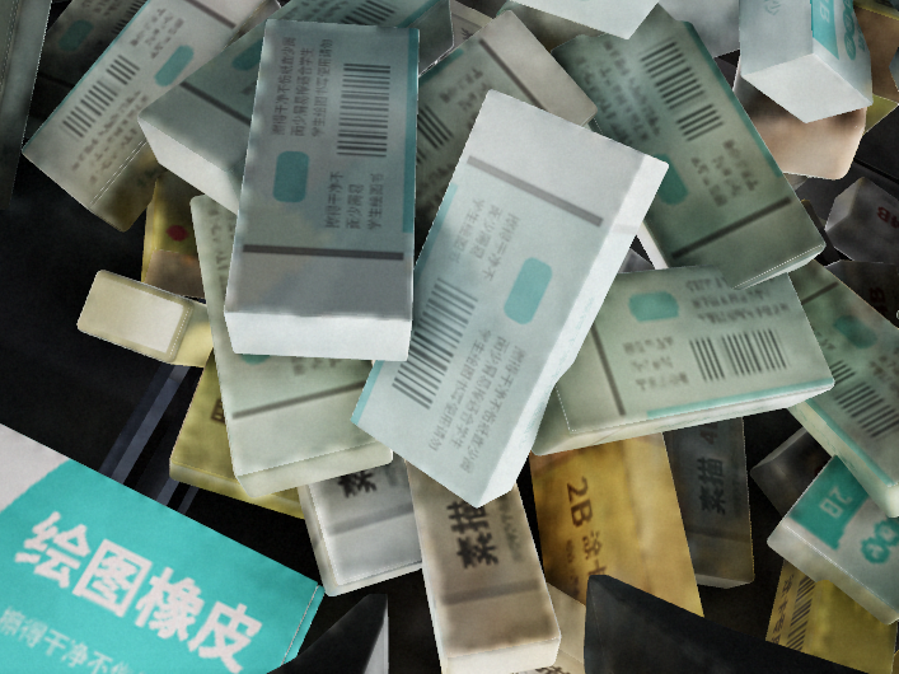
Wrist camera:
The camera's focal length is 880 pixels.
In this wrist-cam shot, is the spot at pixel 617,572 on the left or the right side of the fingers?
Right.
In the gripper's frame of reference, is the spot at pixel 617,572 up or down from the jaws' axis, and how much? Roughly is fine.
Move the gripper 0.01m down.
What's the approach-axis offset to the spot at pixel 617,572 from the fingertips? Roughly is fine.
0.03m more.
